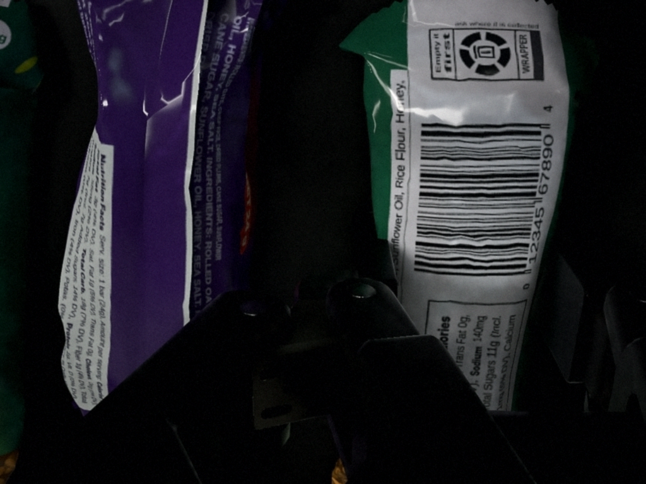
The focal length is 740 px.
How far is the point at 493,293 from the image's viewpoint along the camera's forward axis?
153 millimetres

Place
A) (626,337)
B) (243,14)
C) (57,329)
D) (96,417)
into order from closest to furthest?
(96,417)
(626,337)
(243,14)
(57,329)

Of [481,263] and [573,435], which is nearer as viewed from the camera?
[573,435]

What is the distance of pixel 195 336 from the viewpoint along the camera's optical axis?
0.112m

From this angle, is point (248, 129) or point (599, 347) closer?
point (599, 347)

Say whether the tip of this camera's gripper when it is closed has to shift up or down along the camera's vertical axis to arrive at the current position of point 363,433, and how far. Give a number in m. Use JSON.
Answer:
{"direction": "down", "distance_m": 0.026}

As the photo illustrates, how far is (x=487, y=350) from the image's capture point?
0.516ft

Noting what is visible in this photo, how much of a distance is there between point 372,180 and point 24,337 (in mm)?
101

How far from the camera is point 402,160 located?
147mm

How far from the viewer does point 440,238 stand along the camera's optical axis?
5.89 inches

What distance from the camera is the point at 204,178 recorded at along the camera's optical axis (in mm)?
148

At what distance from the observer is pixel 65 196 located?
175 millimetres

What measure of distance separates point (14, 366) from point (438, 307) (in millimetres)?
106

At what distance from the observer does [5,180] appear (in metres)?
0.161

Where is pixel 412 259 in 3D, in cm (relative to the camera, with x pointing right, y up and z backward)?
(1.8, -0.4, -15.2)

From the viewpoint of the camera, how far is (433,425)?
0.087 metres

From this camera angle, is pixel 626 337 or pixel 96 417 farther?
pixel 626 337

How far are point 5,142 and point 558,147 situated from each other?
0.115 m

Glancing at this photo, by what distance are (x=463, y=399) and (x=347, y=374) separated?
0.119 ft

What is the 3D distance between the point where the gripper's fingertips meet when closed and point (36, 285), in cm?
10.2

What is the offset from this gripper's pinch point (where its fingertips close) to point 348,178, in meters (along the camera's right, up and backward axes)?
(-0.024, 0.017, 0.000)

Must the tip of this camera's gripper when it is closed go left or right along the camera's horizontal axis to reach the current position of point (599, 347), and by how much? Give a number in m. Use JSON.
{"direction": "right", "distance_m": 0.019}

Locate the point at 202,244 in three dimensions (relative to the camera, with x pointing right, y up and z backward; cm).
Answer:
(-2.5, -0.1, -15.2)

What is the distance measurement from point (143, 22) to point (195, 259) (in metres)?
0.048

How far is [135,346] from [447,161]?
77 millimetres

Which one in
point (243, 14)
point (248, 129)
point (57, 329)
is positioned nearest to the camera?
point (243, 14)

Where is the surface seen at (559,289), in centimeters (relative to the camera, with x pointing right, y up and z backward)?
(4.8, -1.0, -14.9)
